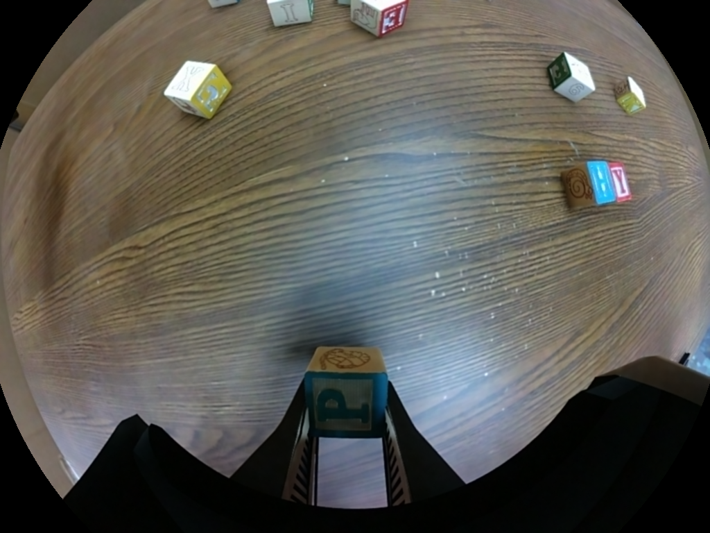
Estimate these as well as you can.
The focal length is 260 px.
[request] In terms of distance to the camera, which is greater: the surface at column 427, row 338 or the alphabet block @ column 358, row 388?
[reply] the surface at column 427, row 338
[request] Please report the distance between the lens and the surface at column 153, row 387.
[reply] 0.149 meters
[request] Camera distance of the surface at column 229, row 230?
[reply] 0.145 meters
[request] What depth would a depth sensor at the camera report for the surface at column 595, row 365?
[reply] 0.152 meters
